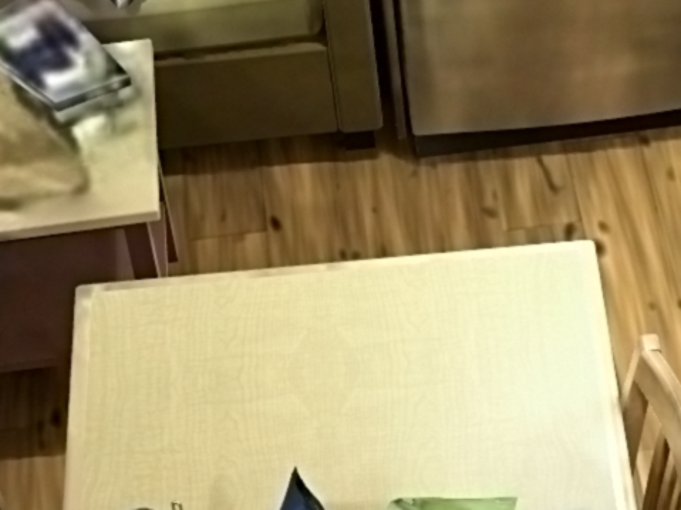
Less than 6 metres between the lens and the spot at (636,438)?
Yep.
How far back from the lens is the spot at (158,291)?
3.44 metres.
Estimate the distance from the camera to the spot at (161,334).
3.38 metres.
